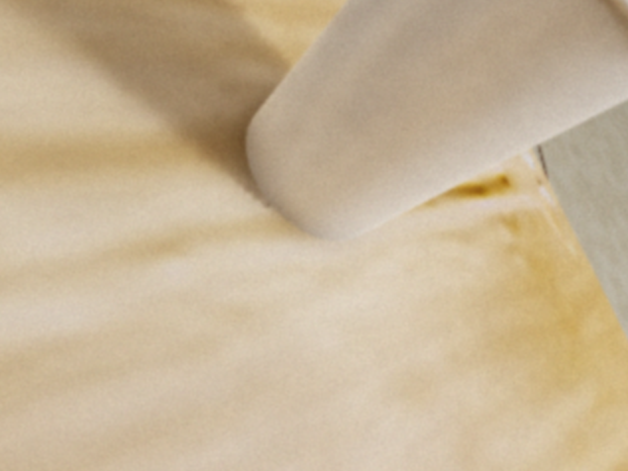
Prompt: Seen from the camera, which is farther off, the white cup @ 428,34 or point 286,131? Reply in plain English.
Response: When the white cup @ 428,34 and point 286,131 are compared by camera distance, the farther is point 286,131.

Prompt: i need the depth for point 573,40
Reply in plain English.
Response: The distance between the lens and point 573,40 is 160 mm.

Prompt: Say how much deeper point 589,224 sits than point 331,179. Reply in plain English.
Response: Measured from the camera, point 589,224 sits behind point 331,179 by 1161 mm.

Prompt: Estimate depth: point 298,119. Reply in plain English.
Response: From the viewpoint of this photo, point 298,119 is 230 mm away.

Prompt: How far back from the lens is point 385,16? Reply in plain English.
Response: From where the picture was taken, point 385,16 is about 192 mm away.

